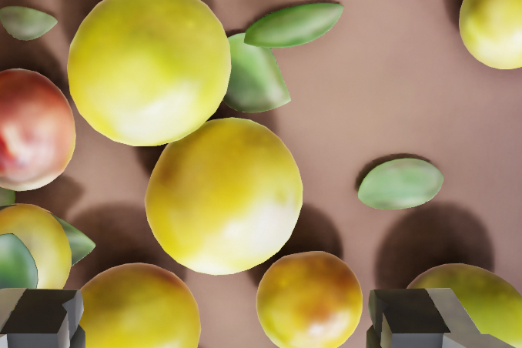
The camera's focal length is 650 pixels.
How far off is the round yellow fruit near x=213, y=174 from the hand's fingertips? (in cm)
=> Estimated at 4.6 centimeters.
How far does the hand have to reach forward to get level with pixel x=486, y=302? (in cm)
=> Roughly 5.6 centimeters ahead of the tips.
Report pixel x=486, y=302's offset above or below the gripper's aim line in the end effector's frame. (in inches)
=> The up/down offset of pixel x=486, y=302 from the tool axis, in the gripper's frame, is 1.2 inches down.
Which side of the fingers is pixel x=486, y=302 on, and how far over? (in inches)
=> 3.0 inches to the right to line up with pixel x=486, y=302.
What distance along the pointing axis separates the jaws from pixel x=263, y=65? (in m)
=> Something like 0.081 meters.
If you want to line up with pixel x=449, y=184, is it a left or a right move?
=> That's right.
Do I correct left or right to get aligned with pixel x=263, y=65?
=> Right for pixel x=263, y=65.
